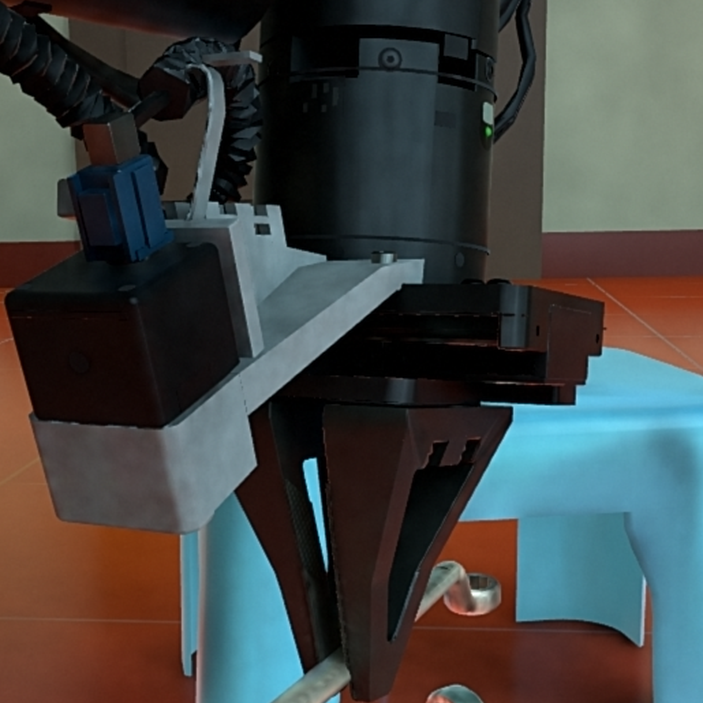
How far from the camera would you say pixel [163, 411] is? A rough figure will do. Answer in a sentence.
Its depth is about 0.22 m.

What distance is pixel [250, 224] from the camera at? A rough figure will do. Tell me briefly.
0.27 m or so.

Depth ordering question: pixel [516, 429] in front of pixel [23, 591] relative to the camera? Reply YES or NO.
YES

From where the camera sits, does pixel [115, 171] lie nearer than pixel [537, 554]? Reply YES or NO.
YES

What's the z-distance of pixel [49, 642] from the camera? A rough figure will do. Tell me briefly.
Around 0.62 m.

